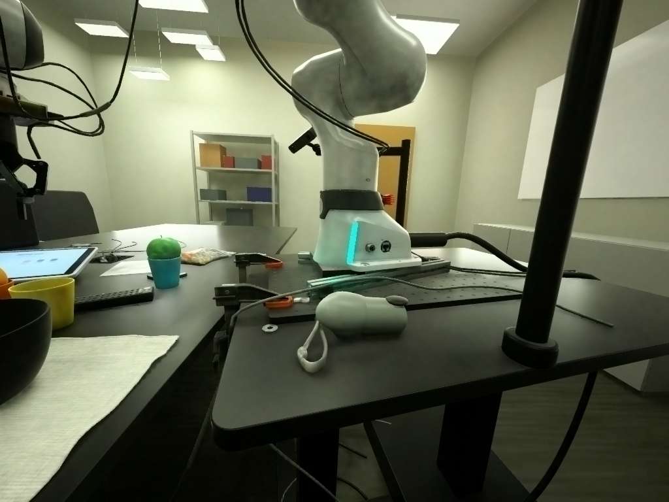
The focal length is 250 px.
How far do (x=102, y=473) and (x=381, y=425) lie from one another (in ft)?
2.85

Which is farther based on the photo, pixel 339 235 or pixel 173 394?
pixel 173 394

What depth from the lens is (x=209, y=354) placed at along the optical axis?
5.121 ft

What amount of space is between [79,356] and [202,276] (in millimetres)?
419

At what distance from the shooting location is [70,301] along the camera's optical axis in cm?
46.1

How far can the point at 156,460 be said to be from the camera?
924 millimetres

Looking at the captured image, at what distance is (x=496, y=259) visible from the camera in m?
0.74

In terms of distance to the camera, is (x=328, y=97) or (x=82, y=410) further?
(x=328, y=97)

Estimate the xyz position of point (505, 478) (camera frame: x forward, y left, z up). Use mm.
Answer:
(728, -508, -675)

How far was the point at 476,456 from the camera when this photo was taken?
2.153 feet

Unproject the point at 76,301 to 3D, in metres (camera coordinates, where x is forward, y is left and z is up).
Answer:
(0.525, 0.553, -0.108)

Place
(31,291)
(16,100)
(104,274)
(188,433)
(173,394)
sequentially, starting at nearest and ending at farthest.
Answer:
1. (16,100)
2. (31,291)
3. (104,274)
4. (188,433)
5. (173,394)

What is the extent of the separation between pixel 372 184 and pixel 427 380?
33.2 centimetres

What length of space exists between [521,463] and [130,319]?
1.42 m

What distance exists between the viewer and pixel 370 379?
231 mm

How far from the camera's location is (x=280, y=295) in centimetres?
35.2

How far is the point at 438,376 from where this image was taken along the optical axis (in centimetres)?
23.6
